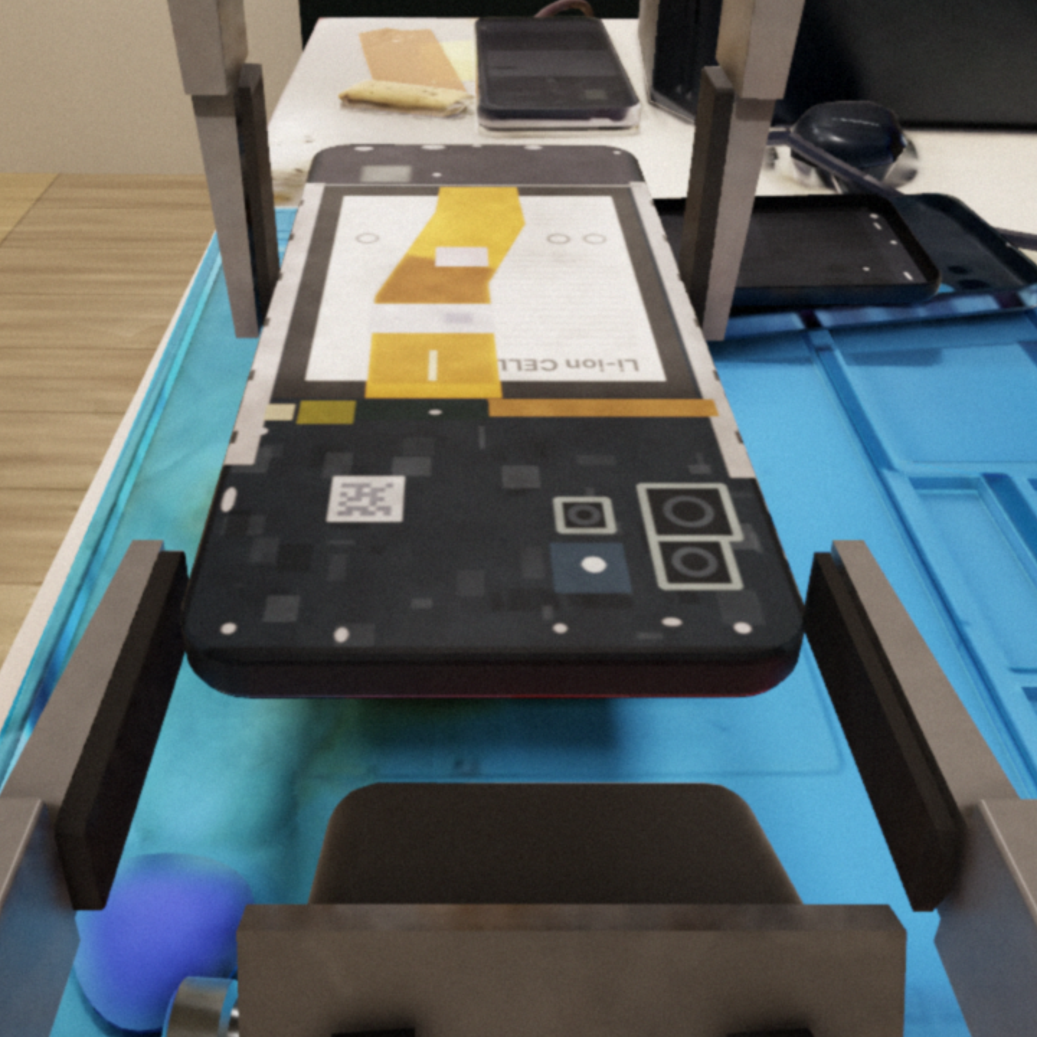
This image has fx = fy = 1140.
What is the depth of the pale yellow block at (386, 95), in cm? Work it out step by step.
Physical size ≈ 6.7 cm
Edges: (343, 91), (466, 105)
Size in pixels = √((466 - 343)² + (105 - 91)²) = 124 px
Distance from the camera = focal length × physical size / size in pixels = 1140 × 6.7 / 124 = 61.6 cm
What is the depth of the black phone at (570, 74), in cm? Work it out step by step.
Physical size ≈ 8.1 cm
Edges: (475, 74), (626, 74)
Size in pixels = 626 - 475 = 151 px
Distance from the camera = focal length × physical size / size in pixels = 1140 × 8.1 / 151 = 61.2 cm
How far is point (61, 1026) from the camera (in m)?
0.20
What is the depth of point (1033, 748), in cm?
24.1
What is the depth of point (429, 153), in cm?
25.9
